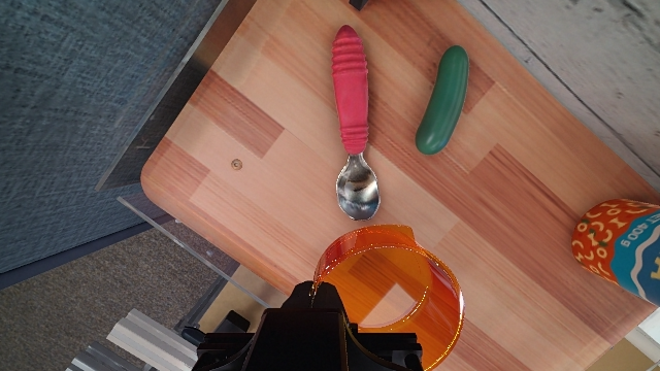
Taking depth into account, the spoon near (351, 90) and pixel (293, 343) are 0.14 meters apart.
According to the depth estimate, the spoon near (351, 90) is 0.16 meters from the camera.
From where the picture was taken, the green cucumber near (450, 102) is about 0.16 meters away.
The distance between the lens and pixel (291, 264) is 0.20 meters.
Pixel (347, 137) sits 0.17 meters from the camera.
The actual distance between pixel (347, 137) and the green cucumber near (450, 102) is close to 0.07 meters.
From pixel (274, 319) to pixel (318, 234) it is 0.12 meters.
